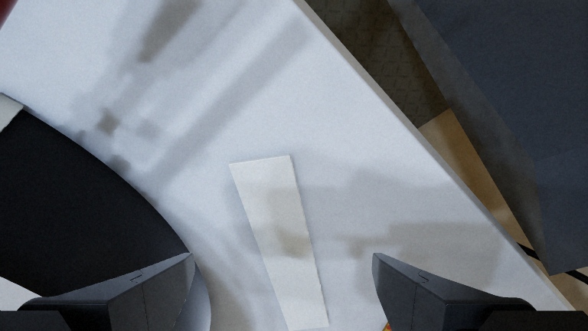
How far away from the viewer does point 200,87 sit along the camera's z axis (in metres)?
0.214

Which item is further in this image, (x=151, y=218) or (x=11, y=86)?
(x=151, y=218)

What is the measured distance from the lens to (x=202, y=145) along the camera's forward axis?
0.783 feet

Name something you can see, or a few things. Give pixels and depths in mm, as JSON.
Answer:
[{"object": "white strip", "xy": [275, 194], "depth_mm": 262}]

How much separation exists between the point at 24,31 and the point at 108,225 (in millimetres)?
107

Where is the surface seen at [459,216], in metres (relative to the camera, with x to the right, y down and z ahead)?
(0.117, 0.036, 0.284)

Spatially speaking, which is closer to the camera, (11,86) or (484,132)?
(11,86)

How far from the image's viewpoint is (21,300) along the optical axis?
0.334 meters

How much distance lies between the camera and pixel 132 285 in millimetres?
137

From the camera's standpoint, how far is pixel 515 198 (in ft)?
1.152

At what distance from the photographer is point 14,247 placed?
17.9 cm

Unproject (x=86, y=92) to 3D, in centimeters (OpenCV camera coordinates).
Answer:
(-11.0, -3.9, 21.4)

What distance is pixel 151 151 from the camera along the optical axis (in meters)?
0.241

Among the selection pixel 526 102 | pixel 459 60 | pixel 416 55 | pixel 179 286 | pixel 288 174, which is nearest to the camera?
pixel 179 286

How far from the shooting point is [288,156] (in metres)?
0.241

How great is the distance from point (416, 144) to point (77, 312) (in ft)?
0.632

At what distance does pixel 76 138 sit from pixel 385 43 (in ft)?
2.856

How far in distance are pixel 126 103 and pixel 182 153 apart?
43 mm
